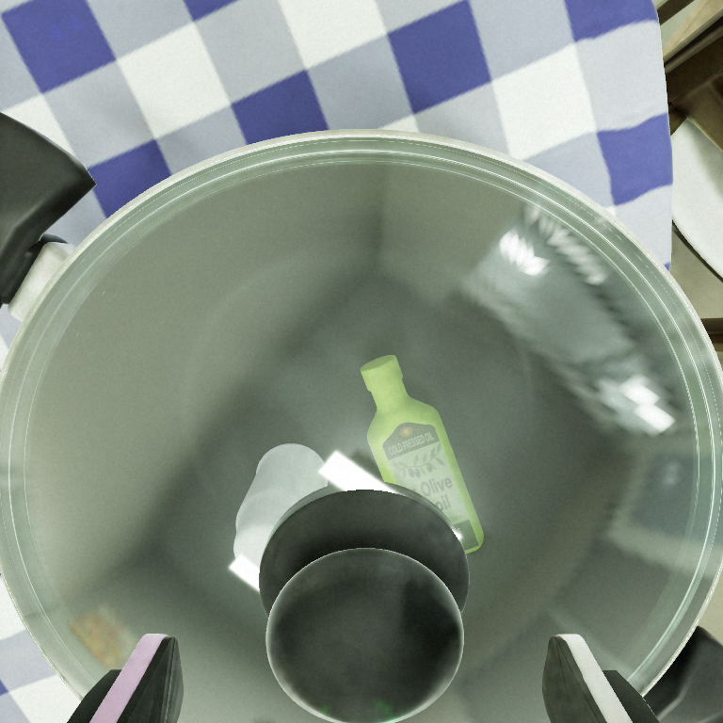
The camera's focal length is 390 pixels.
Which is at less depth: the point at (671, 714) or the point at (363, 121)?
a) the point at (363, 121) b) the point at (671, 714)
b)
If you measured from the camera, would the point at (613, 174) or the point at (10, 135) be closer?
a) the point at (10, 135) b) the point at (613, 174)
a)
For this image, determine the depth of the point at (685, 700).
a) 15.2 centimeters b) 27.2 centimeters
a)
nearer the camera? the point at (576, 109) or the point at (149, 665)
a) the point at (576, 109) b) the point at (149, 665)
b)
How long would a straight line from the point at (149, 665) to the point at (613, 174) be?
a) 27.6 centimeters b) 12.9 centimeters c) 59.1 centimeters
a)
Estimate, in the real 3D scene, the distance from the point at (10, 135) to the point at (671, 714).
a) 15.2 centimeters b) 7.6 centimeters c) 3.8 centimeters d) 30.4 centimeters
d)
